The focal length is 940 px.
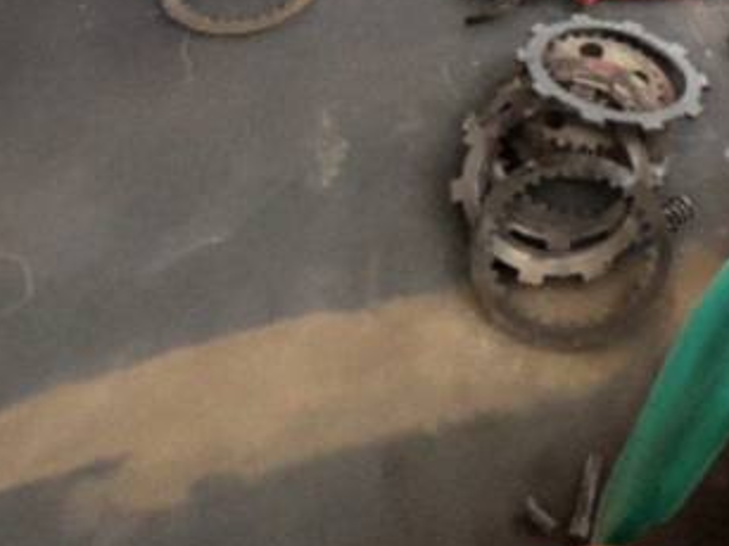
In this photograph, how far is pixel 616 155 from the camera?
21.00 inches

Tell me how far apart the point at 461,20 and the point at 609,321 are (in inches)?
9.48

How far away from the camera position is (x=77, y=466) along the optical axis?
0.513 m

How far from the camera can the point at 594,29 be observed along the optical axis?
57.8 cm

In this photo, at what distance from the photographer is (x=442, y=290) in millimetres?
521

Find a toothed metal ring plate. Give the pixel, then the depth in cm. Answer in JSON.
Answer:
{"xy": [568, 338], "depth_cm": 49.0}

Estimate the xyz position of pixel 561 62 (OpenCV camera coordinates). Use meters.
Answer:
(0.117, -0.125, 0.542)

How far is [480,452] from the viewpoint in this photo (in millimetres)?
475

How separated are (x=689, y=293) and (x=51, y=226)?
0.367 m

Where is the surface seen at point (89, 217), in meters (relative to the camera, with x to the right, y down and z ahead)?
(-0.154, -0.034, 0.586)

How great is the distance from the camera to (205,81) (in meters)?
0.623

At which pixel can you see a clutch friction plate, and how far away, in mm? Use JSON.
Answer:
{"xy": [578, 231], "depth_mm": 516}

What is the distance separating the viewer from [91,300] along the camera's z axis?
0.558 meters

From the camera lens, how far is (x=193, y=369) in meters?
0.526

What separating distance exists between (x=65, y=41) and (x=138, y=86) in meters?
0.069
